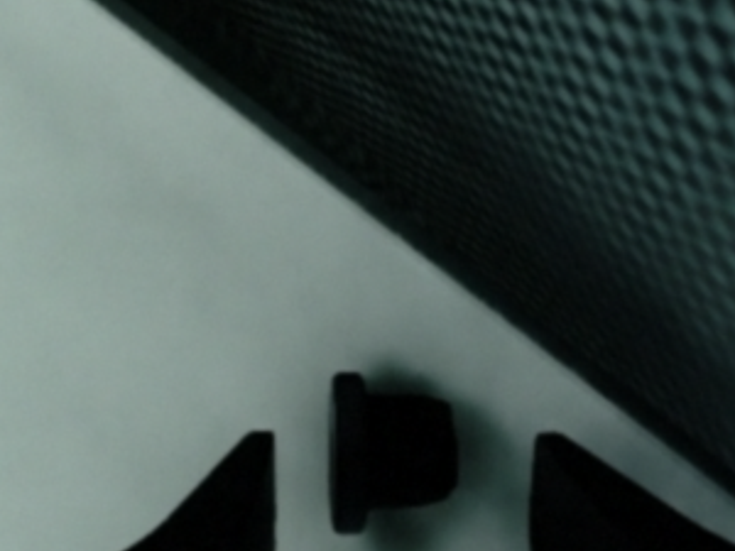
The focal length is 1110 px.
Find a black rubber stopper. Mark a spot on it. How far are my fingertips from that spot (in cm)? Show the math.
Where the fingertips would meet: at (402, 477), depth ≈ 12.7 cm
Black rubber stopper: at (398, 442), depth ≈ 12.7 cm
Forward = object depth - fingertip depth = 12.7 - 12.7 = 0.0 cm
Right of the fingertips ≈ -0.1 cm
Down from the fingertips ≈ -0.4 cm
Distance = sqrt(forward^2 + right^2 + down^2) = sqrt(0.0^2 + (-0.1)^2 + (-0.4)^2) = 0.4 cm
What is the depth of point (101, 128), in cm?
15.6
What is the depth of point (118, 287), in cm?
15.3
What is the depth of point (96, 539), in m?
0.15
